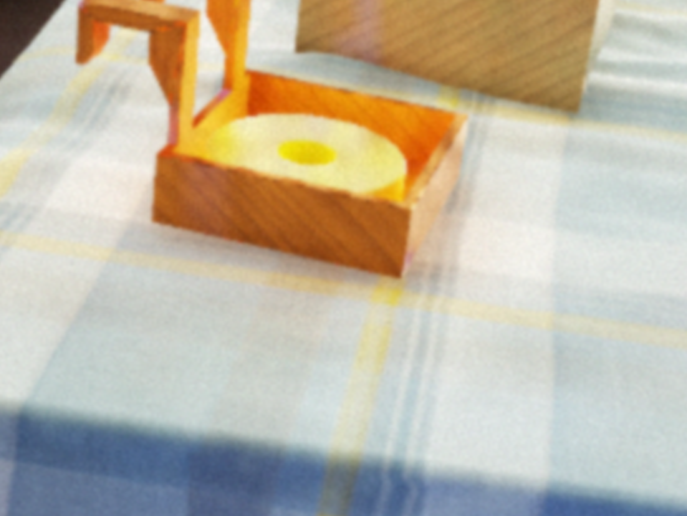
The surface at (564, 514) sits 27.6 centimeters from the camera.
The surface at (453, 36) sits 42.8 centimeters from the camera.
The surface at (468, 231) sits 35.9 centimeters from the camera.
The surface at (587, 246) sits 35.9 centimeters from the camera.
